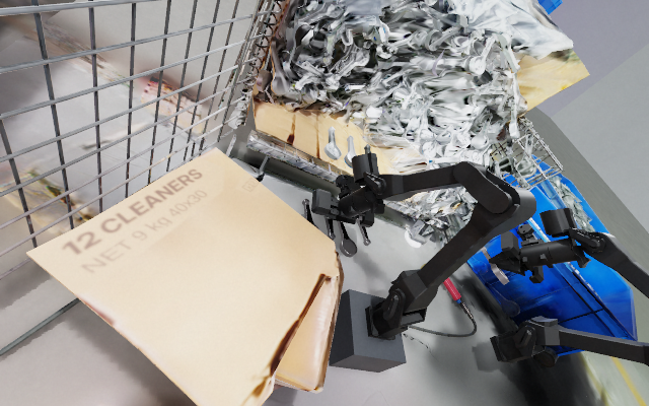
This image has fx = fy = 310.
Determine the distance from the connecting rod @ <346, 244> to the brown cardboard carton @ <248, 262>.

about 48.7 centimeters

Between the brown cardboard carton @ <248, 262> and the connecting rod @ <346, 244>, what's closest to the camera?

the brown cardboard carton

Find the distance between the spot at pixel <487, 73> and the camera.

about 101.8 centimeters

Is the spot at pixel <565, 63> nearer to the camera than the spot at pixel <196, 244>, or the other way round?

the spot at pixel <196, 244>

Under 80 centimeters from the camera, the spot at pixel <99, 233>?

yes

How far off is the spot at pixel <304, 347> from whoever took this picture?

about 47.2 centimeters

